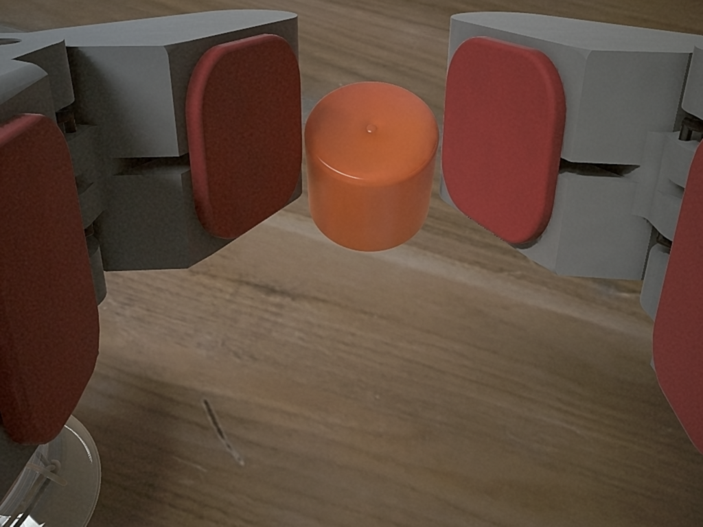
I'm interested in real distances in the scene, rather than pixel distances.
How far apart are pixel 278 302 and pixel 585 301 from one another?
161 millimetres

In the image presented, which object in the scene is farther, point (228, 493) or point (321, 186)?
point (228, 493)

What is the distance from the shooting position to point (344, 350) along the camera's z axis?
352mm

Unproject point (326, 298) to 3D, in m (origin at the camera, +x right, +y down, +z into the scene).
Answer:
(-0.013, 0.018, 0.367)

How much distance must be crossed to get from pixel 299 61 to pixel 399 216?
0.333 meters

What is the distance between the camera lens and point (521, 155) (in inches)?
4.21

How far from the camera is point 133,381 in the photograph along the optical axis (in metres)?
0.346

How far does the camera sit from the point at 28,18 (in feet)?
1.541

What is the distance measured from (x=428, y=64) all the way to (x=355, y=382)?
0.218m

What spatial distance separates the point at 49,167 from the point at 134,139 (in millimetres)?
33

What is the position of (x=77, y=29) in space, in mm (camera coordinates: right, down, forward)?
(-43, -37, 109)

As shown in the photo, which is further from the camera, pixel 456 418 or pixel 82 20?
pixel 82 20

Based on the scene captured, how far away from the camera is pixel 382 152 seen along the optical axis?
0.437 ft

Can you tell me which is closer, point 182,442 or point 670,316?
point 670,316

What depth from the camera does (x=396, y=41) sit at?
0.456 metres

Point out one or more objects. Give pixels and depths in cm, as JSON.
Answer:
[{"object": "orange cap", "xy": [384, 193], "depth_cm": 13.3}]

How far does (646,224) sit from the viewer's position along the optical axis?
0.103m

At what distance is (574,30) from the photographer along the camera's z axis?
0.111 meters
